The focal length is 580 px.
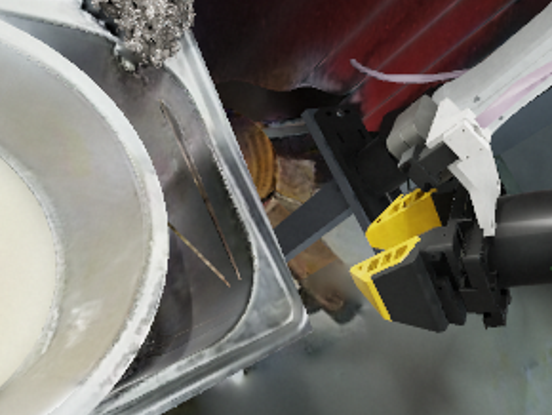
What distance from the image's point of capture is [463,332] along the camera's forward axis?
1.82 m

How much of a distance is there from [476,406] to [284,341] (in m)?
1.39

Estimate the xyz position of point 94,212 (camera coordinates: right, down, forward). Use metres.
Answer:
(-0.159, 0.004, 0.551)

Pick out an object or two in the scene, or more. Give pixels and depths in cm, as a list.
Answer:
- grey scrubber (134, 4): 55.3 cm

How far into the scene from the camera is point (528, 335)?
2.00m

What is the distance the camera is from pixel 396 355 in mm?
1632

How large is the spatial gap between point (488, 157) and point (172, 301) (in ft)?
1.43

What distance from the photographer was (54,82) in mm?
524

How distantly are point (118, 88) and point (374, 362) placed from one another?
1177 millimetres

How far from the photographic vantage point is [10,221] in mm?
564

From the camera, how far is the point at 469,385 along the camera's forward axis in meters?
1.73

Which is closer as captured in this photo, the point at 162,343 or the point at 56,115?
the point at 56,115

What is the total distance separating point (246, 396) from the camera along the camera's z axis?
134.4cm

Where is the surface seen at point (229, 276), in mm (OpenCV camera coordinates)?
(-43, 68, 592)

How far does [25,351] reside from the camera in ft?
1.74

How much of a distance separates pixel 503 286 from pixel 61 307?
387 mm

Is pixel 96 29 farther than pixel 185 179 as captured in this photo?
No

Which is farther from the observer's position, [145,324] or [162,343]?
[162,343]
